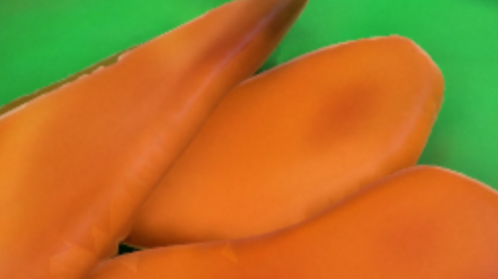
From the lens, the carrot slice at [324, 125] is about 6.7 centimetres away.
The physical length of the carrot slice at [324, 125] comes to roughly 5.0 centimetres.
